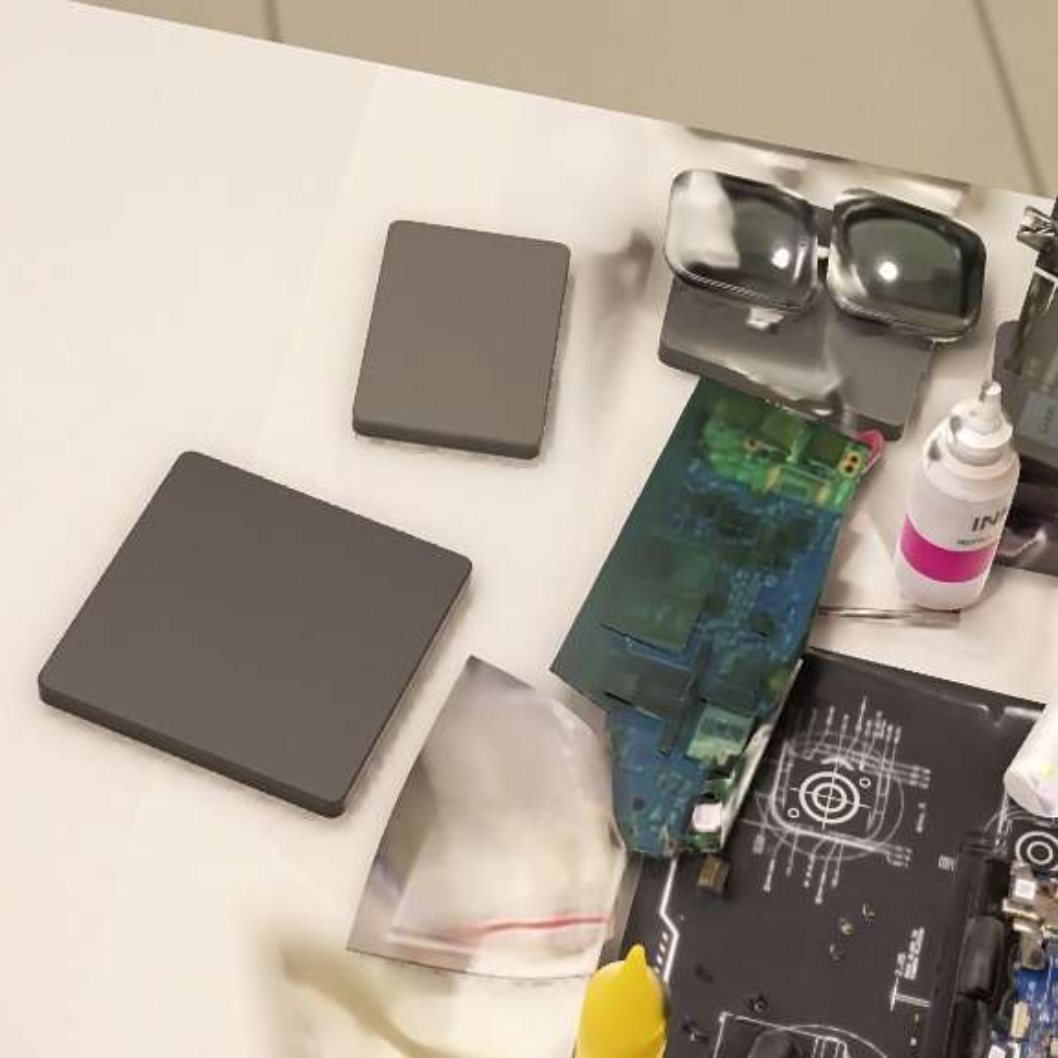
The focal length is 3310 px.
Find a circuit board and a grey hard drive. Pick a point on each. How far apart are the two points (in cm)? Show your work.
Circuit board: pixel (713, 577), depth ≈ 133.8 cm
Grey hard drive: pixel (428, 318), depth ≈ 142.3 cm
Gap in the image plane ≈ 16.3 cm
Depth gap = 142.3 - 133.8 = 8.5 cm
Straight-line distance = sqrt(gap in the image plane^2 + depth gap^2) = sqrt(16.3^2 + 8.5^2) = 18.4 cm
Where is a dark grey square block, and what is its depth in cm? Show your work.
Position in the image: (204, 592)
Opposite edges: (106, 569), (409, 692)
Size in pixels = sqrt((409 - 106)^2 + (692 - 569)^2) = 327 px
Actual size ≈ 13.3 cm
Distance from the camera = focal length * actual size / size in pixels = 3310 * 13.3 / 327 = 134.6 cm
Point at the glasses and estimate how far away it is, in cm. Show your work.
Position in the image: (910, 265)
Opposite edges: (667, 225), (984, 278)
Size in pixels = sqrt((984 - 667)^2 + (278 - 225)^2) = 321 px
Actual size ≈ 14.1 cm
Distance from the camera = focal length * actual size / size in pixels = 3310 * 14.1 / 321 = 145.4 cm
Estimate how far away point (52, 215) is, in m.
1.452
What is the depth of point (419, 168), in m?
1.492
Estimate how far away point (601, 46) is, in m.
2.739
